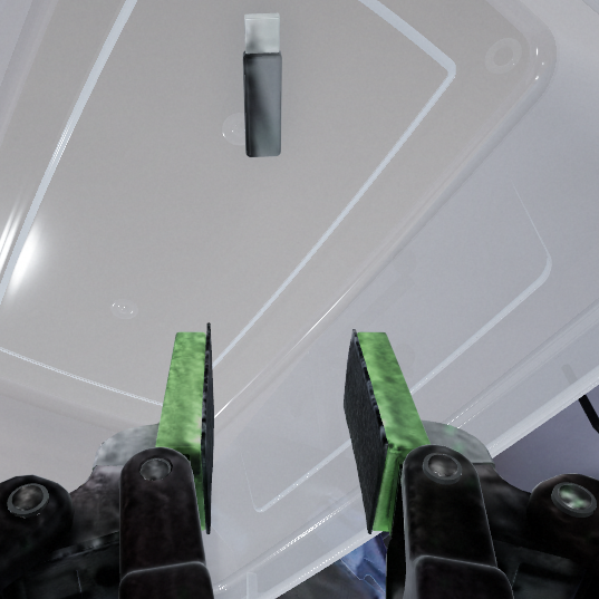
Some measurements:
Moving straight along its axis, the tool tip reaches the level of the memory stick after 11.8 centimeters.
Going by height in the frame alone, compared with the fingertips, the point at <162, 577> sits lower.
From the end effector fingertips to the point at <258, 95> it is 12.3 centimeters.
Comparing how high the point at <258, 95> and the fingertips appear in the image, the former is higher.
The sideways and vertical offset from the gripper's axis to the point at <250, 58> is 0.6 centimeters to the left and 5.1 centimeters up.
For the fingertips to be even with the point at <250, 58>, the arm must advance 11.4 centimeters.
